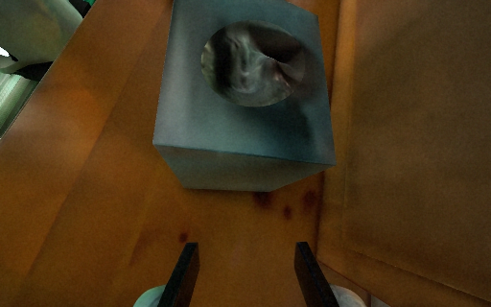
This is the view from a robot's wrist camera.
end effector tip to the blue tissue box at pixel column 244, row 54 distance: 135 millimetres.
the spot at pixel column 175, row 40 side-to-side offset from the fingertips: 42 millimetres left.
jaw tip to the spot at pixel column 91, row 164 distance: 199 millimetres.
